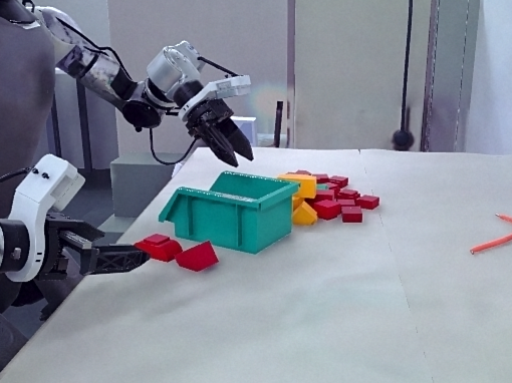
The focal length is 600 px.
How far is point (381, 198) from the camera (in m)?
1.111
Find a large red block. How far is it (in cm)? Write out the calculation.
Pixel: (193, 259)
Edges: (179, 266), (213, 251)
Size in the image = √((213 − 179)² + (266 − 251)²) = 37 px
Actual size ≈ 4.9 cm
Distance = focal length × actual size ÷ size in the image = 600 × 4.9 ÷ 37 = 79.5 cm
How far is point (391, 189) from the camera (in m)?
1.164
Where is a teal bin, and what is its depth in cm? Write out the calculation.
Pixel: (240, 210)
Edges: (171, 195), (291, 221)
Size in the image = √((291 − 171)² + (221 − 195)²) = 123 px
Actual size ≈ 17.9 cm
Distance = focal length × actual size ÷ size in the image = 600 × 17.9 ÷ 123 = 87.3 cm
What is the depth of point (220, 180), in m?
0.949
